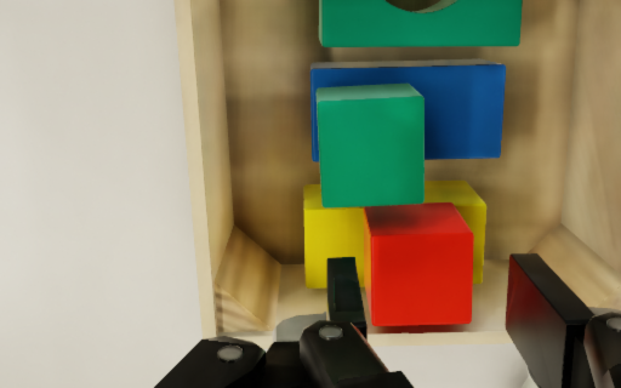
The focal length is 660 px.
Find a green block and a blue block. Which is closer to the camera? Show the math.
Green block: at (352, 152), depth ≈ 17.9 cm
Blue block: at (462, 89), depth ≈ 20.2 cm
Comparison: 17.9 < 20.2
Closer to the camera: green block
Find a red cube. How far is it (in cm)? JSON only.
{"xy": [436, 290], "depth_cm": 19.0}
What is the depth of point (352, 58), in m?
0.229
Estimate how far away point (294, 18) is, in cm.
22.5
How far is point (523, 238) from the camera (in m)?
0.249
